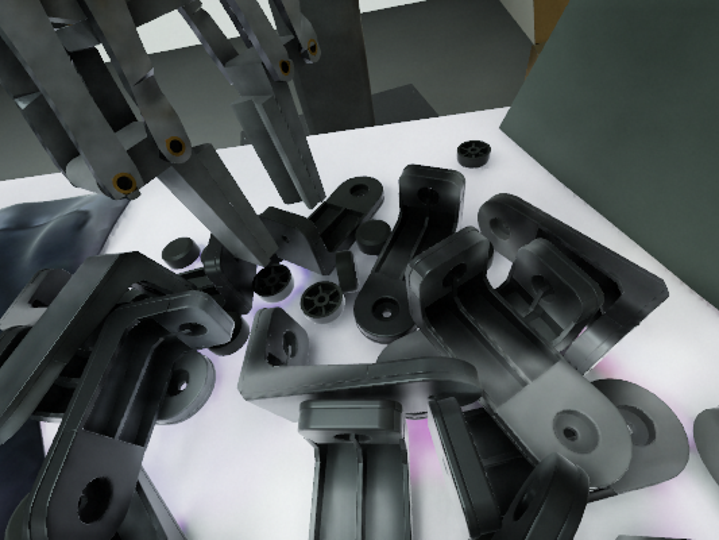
* **true distance the spot at column 62, row 483 to the spot at column 16, row 488:** 0.071 m
* **camera range to the spot at column 296, row 49:** 0.137 m
* **viewer distance to the black bracket at pixel column 101, row 411:** 0.126 m
* **the spot at column 395, row 289 depth (from camera):** 0.167 m
